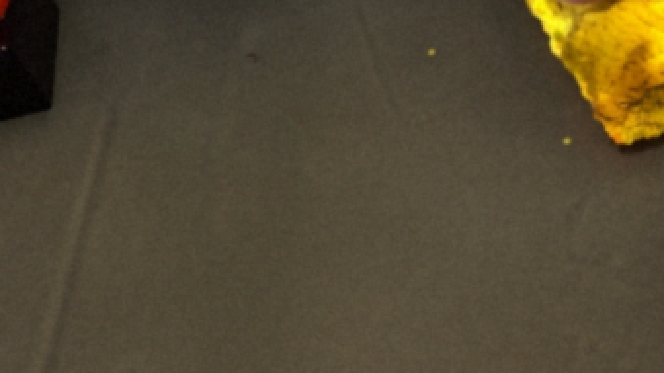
Looking through the camera, the spot at (x=100, y=157) is about forty-two inches away.
From the lens, the spot at (x=616, y=192) is about thirty-six inches away.
The picture puts the spot at (x=571, y=243) at a depth of thirty-six inches.
The depth of the spot at (x=124, y=282) is thirty-nine inches.
